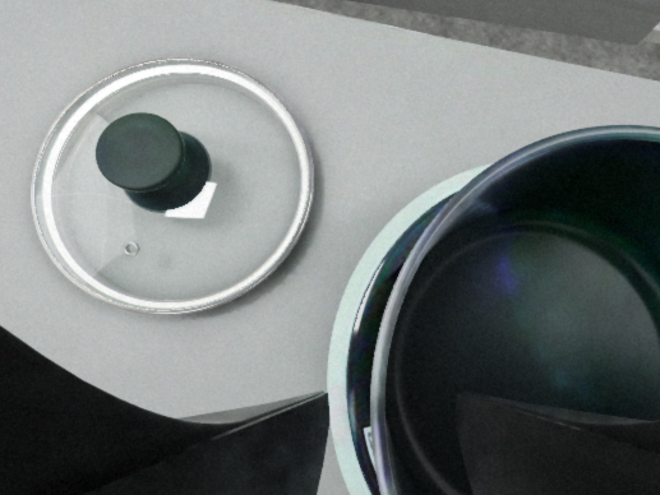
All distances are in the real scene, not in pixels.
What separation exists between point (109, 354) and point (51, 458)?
0.29 meters

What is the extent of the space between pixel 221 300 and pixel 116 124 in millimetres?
125

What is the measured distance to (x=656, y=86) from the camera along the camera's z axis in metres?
0.28

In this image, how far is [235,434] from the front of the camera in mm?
45

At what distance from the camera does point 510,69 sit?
11.53 inches

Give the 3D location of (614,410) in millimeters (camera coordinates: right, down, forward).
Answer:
(160, 91, 174)

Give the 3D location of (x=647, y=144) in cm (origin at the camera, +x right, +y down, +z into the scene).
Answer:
(12.4, -4.0, 12.0)

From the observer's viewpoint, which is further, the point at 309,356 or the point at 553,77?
the point at 553,77

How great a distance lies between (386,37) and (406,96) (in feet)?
0.19

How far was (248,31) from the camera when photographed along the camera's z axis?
316mm

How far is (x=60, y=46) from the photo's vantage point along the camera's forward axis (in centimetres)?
32.4

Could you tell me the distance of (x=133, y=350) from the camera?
276 mm

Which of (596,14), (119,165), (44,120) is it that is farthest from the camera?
(596,14)

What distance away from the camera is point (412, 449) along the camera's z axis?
0.18m

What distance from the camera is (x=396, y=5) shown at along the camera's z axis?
1176mm

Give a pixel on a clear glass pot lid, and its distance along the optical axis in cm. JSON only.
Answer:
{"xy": [198, 161], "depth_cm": 25.6}

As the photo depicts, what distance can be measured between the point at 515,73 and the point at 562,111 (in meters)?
0.05

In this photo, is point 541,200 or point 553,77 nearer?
point 541,200
